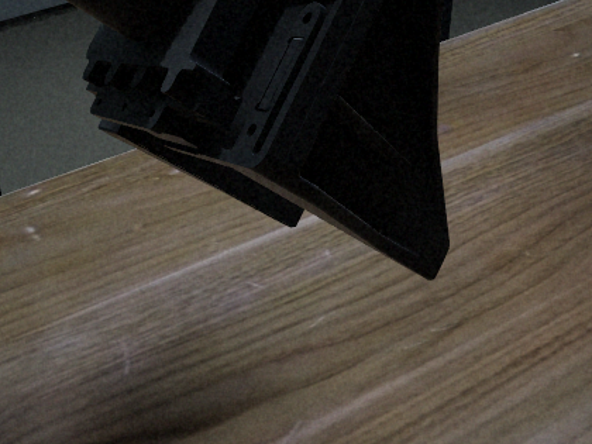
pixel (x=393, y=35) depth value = 8.9 in
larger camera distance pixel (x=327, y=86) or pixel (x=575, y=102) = pixel (x=575, y=102)
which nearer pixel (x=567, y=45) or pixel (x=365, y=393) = pixel (x=365, y=393)
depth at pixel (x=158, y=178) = 18.3 in
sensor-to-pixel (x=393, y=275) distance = 15.9 in
